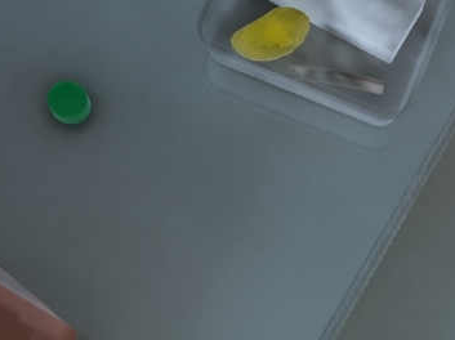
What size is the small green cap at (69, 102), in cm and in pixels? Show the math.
Real span ~ 2.4 cm
Endpoints: (47, 102), (90, 102)
Span in pixels = 90 - 47 = 43 px
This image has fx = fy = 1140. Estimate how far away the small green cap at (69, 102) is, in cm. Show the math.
Distance = focal length * real span / span in pixels = 1140 * 2.4 / 43 = 63.6 cm
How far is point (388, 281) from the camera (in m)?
1.03
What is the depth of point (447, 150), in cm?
107.6
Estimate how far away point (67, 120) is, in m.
0.62
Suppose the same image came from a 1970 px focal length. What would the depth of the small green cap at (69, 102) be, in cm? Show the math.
Distance = focal length * real span / span in pixels = 1970 * 2.4 / 43 = 110.0 cm
